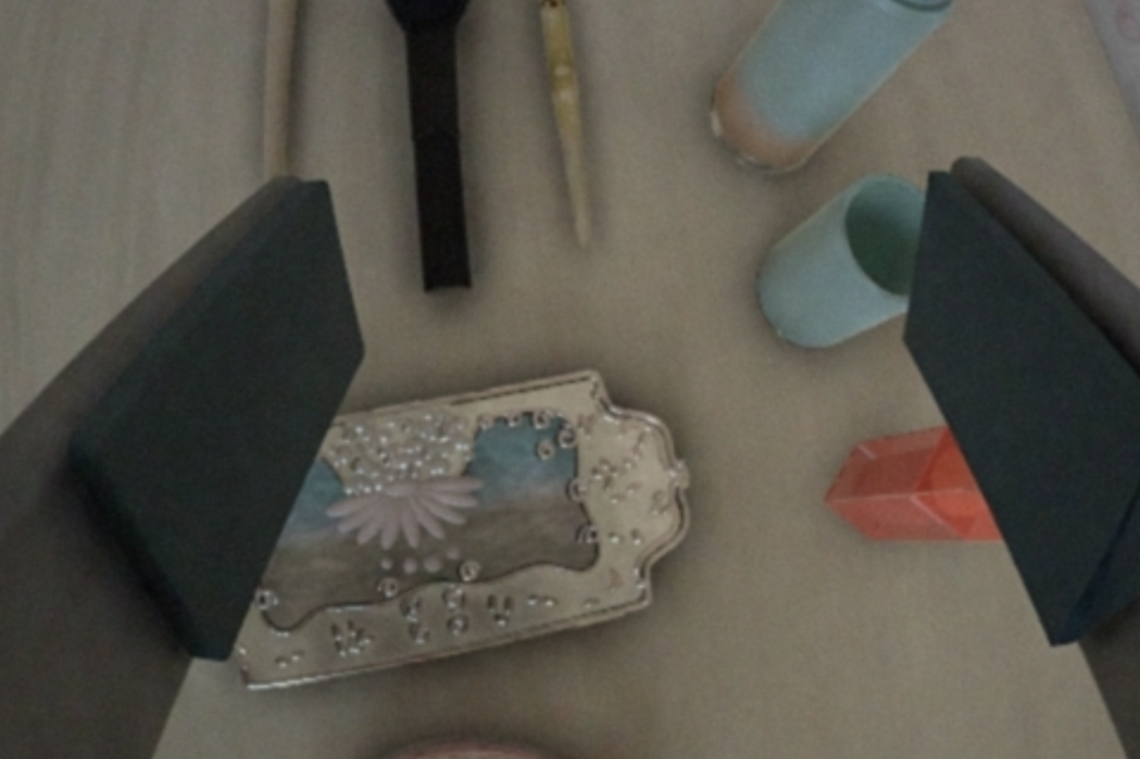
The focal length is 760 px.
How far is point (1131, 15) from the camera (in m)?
0.26
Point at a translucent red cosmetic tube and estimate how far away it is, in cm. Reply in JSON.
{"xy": [886, 488], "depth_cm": 17.0}
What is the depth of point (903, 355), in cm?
21.6
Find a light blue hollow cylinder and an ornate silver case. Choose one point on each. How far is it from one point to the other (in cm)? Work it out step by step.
Light blue hollow cylinder: pixel (838, 286), depth ~ 16.9 cm
Ornate silver case: pixel (458, 515), depth ~ 16.1 cm
Offset across the image ~ 9.9 cm
Depth offset = 16.9 - 16.1 = 0.8 cm
Straight-line distance = sqrt(offset across the image**2 + depth offset**2) = sqrt(9.9**2 + 0.8**2) = 9.9 cm
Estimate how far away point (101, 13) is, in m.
0.18
